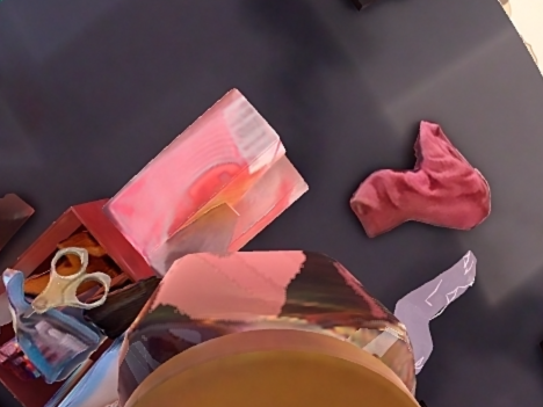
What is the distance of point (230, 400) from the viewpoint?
0.281ft

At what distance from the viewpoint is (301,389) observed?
0.284 ft

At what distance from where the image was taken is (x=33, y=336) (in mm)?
324

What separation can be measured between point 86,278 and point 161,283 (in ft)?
0.713

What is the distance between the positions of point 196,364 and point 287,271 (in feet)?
0.250

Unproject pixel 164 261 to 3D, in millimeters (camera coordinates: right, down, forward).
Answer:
(-62, 33, 264)

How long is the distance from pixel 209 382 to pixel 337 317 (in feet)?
0.123

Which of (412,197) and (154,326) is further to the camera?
(412,197)

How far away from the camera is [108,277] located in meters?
0.349

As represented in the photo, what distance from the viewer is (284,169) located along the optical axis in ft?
1.003

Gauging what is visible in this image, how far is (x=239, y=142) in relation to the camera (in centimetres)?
25.9

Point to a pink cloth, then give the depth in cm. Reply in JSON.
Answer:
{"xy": [458, 186], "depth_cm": 43.7}

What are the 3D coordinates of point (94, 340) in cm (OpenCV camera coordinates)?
(-14.2, 10.9, 34.7)

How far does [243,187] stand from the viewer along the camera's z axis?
27.3cm

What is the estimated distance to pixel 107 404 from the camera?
0.314 meters

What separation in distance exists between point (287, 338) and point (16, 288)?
0.986 feet
